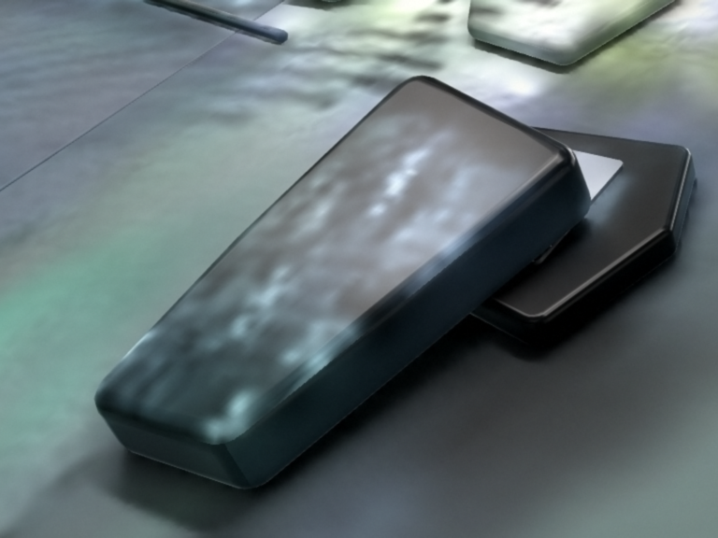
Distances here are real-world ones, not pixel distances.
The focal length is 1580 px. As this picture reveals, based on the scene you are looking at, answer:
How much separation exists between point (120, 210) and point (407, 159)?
188mm

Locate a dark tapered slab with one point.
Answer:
(365, 223)

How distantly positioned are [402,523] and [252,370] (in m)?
0.080

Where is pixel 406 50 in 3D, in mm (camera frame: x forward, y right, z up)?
(806, 24, 112)

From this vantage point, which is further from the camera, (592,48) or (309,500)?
(592,48)

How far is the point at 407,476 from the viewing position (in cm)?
55.5

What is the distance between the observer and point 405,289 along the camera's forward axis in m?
0.573

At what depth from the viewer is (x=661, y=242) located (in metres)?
0.600

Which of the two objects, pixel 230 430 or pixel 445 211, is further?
pixel 445 211

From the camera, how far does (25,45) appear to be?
3.119 ft

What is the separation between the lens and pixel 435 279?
0.576m

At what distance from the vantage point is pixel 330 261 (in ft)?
1.971

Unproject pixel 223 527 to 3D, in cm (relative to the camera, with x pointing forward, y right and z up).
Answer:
(56.2, -4.8, -9.2)

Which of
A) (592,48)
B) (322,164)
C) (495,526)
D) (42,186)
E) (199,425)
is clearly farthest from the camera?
(42,186)

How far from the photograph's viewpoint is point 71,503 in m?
0.597

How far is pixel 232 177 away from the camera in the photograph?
29.74 inches

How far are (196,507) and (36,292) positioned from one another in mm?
189

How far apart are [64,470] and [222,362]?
8.5cm
